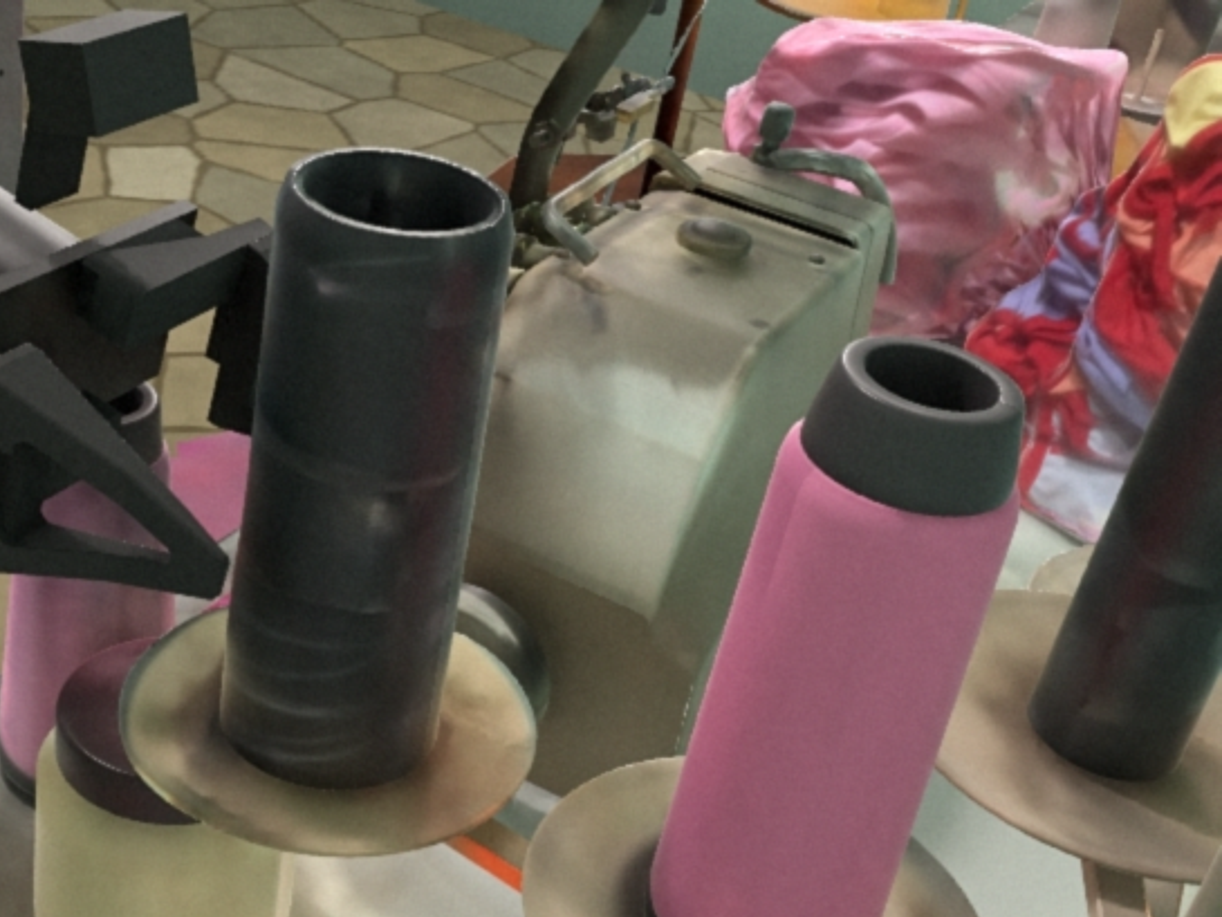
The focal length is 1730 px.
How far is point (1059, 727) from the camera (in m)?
0.475
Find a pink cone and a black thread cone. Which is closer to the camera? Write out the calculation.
Pink cone: pixel (884, 682), depth ≈ 38.4 cm
Black thread cone: pixel (364, 604), depth ≈ 46.6 cm
Depths: 38.4 < 46.6
Closer to the camera: pink cone
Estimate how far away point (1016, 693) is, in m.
0.502
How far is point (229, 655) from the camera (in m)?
0.498
